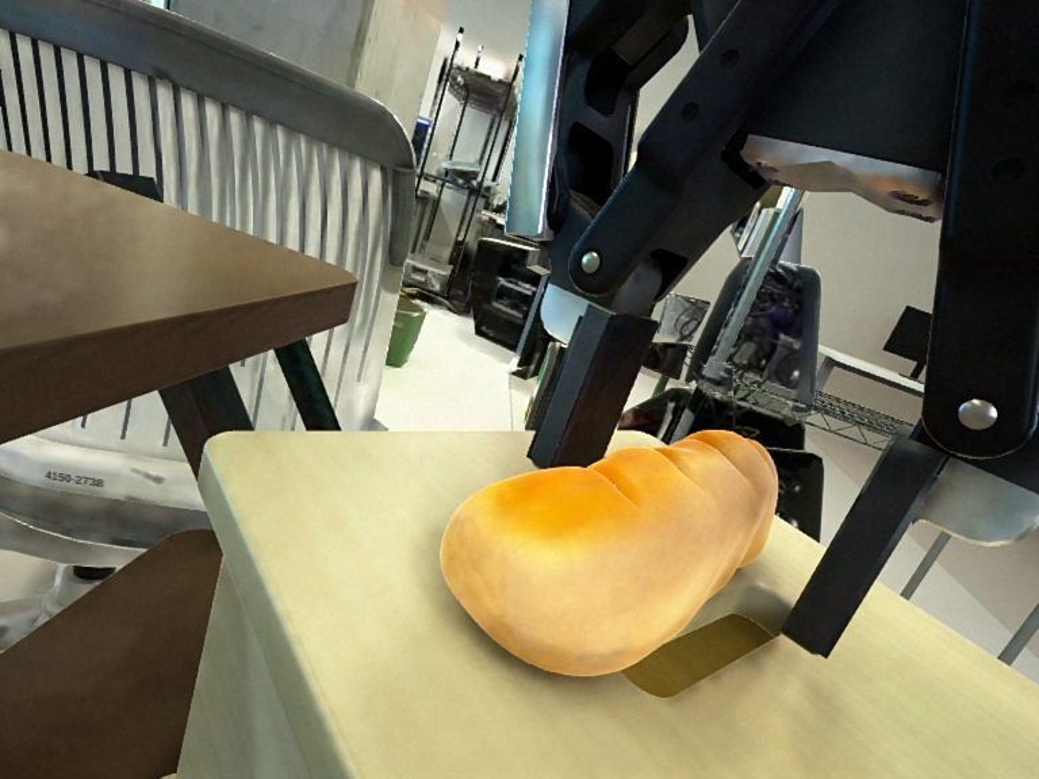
The bread loaf at 709,499 is approximately 3cm in width.
Looking through the camera, the bread loaf at 709,499 is about 10cm away.
